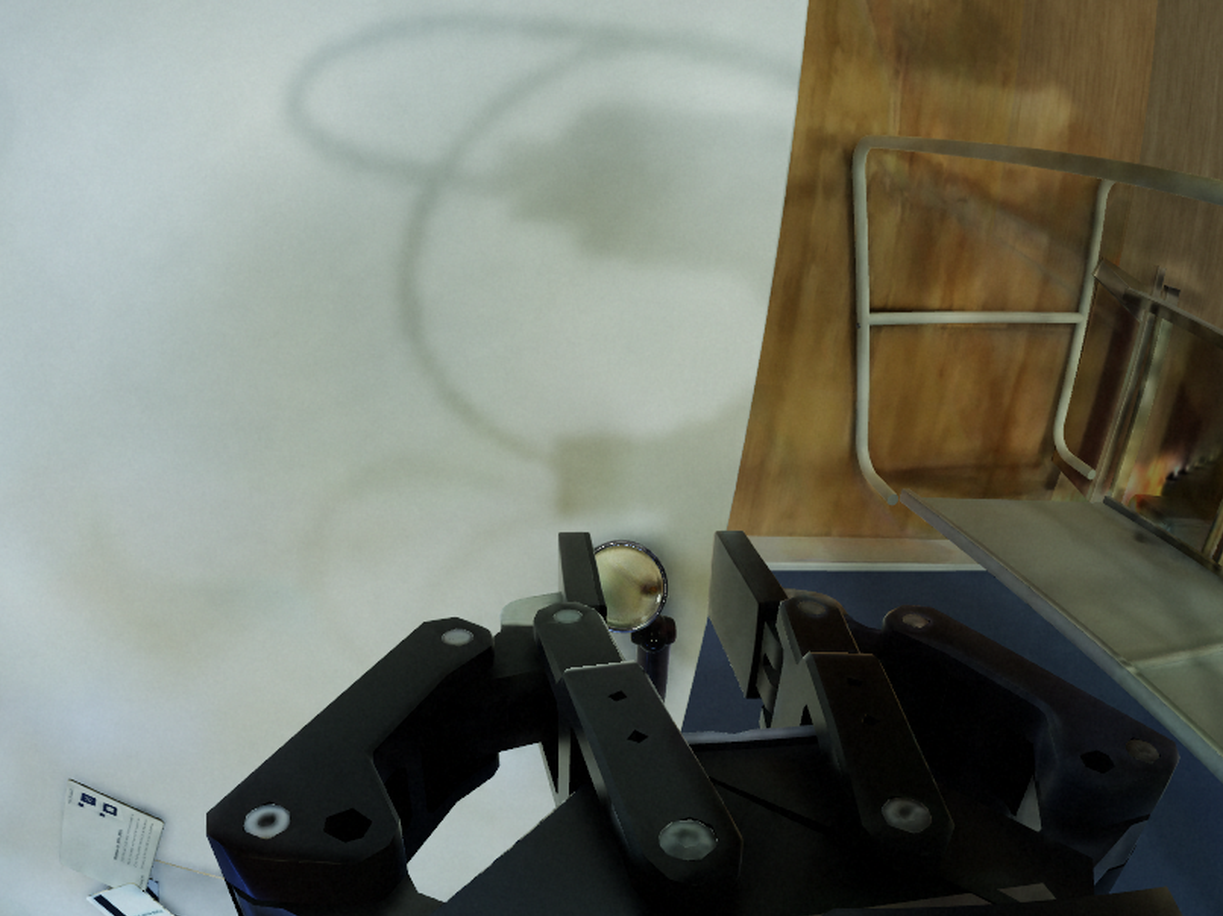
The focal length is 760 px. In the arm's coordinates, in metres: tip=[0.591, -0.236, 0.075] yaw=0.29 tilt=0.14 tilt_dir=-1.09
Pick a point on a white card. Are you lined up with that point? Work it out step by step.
White card: pixel (122, 900)
Going straight down, the gripper lands at: (606, 446)
Error right in the image ≈ -0.260 m
Error up in the image ≈ -0.259 m
Image right, in the arm's axes = (cos(yaw), sin(yaw)) = (cos(0.29), sin(0.29)) = (0.958, 0.286)
Image up, in the arm's axes = (-sin(yaw), cos(yaw)) = (-0.286, 0.958)
Move = error right * image right + error up * image up = -0.260 * (0.958, 0.286) + (-0.259) * (-0.286, 0.958) = (-0.175, -0.322) m
Goal = tip + move = (0.591, -0.236) + (-0.175, -0.322) = (0.416, -0.558) m
Length of the move = sqrt((-0.175)^2 + (-0.322)^2) = 0.366 m
Lined up (within 0.02 m)? 0.366 >= 0.02, so no
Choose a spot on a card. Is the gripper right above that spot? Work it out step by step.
Card: pixel (99, 831)
Going straight down, the gripper lands at: (606, 446)
Error right in the image ≈ -0.248 m
Error up in the image ≈ -0.198 m
Image right, in the arm's axes = (cos(yaw), sin(yaw)) = (cos(0.29), sin(0.29)) = (0.958, 0.286)
Image up, in the arm's axes = (-sin(yaw), cos(yaw)) = (-0.286, 0.958)
Move = error right * image right + error up * image up = -0.248 * (0.958, 0.286) + (-0.198) * (-0.286, 0.958) = (-0.181, -0.261) m
Goal = tip + move = (0.591, -0.236) + (-0.181, -0.261) = (0.410, -0.497) m
Length of the move = sqrt((-0.181)^2 + (-0.261)^2) = 0.318 m
Lined up (within 0.02 m)? 0.318 >= 0.02, so no
